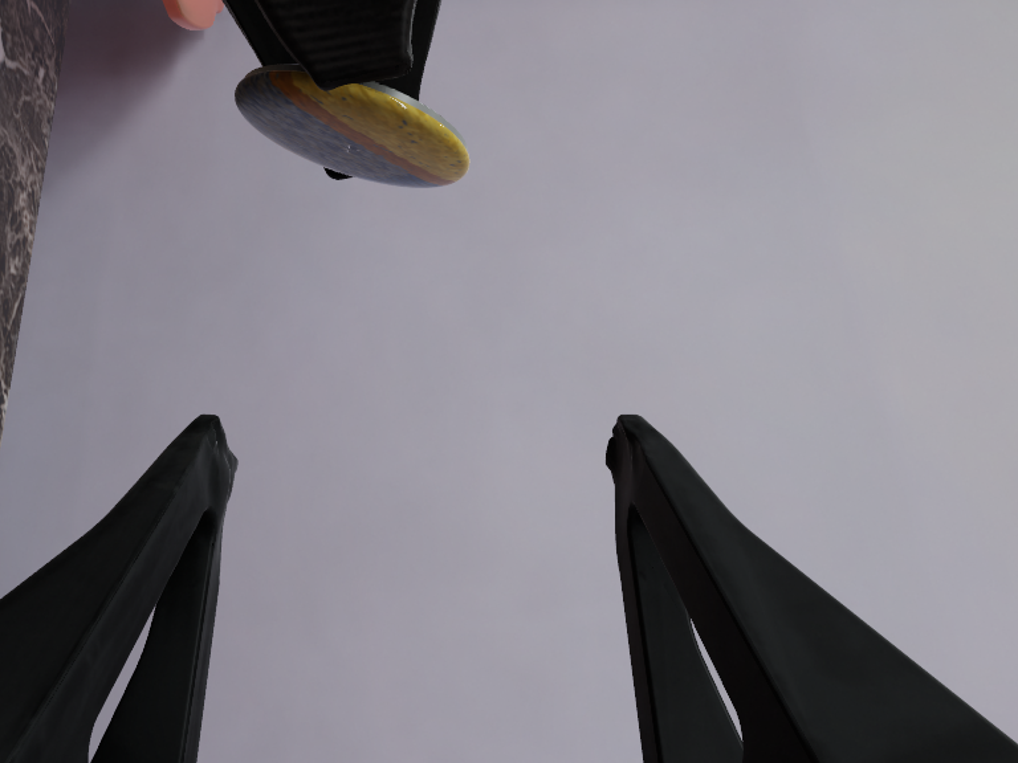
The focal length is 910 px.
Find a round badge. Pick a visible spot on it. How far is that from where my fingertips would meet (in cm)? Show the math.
Where the fingertips would meet: pixel (423, 454), depth ≈ 14.6 cm
Round badge: pixel (375, 114), depth ≈ 14.7 cm
Forward = object depth − fingertip depth = 14.7 − 14.6 = 0.1 cm
Right of the fingertips ≈ -0.8 cm
Down from the fingertips ≈ -5.5 cm
Straight-line distance = √(forward² + right² + down²) = √(0.1² + (-0.8)² + (-5.5)²) = 5.6 cm
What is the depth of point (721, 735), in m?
0.12
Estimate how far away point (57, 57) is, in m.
0.62
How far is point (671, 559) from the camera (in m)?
0.11
